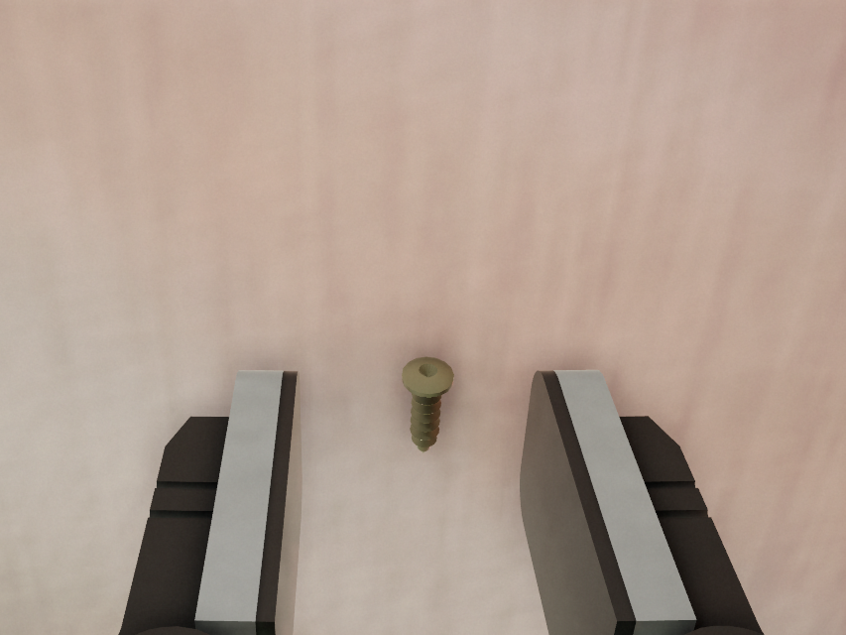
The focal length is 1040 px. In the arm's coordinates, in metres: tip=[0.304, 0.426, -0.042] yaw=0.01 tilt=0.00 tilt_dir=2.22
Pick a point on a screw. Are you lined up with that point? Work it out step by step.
Screw: pixel (426, 410)
Where the gripper would land: (410, 393)
Error right in the image ≈ 0.002 m
Error up in the image ≈ 0.001 m
Image right, in the arm's axes = (cos(yaw), sin(yaw)) = (cos(0.01), sin(0.01)) = (1.000, 0.010)
Image up, in the arm's axes = (-sin(yaw), cos(yaw)) = (-0.010, 1.000)
Move = error right × image right + error up × image up = 0.002 × (1.000, 0.010) + 0.001 × (-0.010, 1.000) = (0.002, 0.001) m
Target = tip + move = (0.304, 0.426) + (0.002, 0.001) = (0.306, 0.427) m
Distance to move = √(0.002² + 0.001²) = 0.002 m
Lined up (within 0.02 m)? 0.002 < 0.02, so yes
